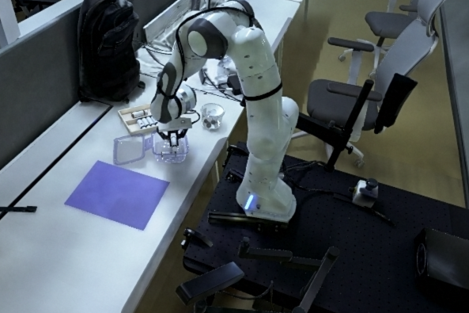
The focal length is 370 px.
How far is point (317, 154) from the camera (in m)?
2.804
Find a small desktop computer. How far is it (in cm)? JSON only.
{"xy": [468, 281], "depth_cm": 114.8}
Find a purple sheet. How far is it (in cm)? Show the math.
Pixel: (104, 184)
Opposite edges: (81, 181), (156, 206)
Apparent size = sqrt((156 - 81)^2 + (206 - 181)^2) = 79 px
True size: about 32.4 cm
Distance = focal length * true size / apparent size = 370 * 32.4 / 79 = 151.7 cm
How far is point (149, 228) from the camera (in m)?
1.328
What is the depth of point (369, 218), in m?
1.398
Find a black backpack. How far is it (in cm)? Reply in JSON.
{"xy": [107, 59], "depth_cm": 171.8}
